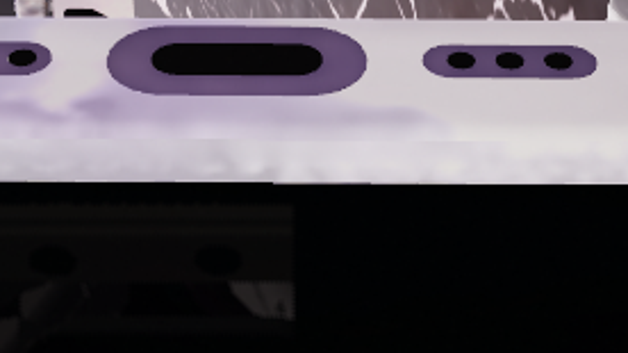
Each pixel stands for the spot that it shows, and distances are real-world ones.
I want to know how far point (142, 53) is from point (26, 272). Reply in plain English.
From point (142, 53) to point (26, 272) it is 13 mm.

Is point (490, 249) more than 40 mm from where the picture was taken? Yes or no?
yes

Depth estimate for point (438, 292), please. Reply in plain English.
The z-distance from the camera to point (438, 292) is 92 mm.

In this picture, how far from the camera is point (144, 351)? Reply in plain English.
Point (144, 351) sits 95 mm from the camera.

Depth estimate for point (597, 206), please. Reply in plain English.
The z-distance from the camera to point (597, 206) is 88 mm.

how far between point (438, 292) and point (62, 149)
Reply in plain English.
In the real scene, point (438, 292) and point (62, 149) are separated by 22 mm, point to point.

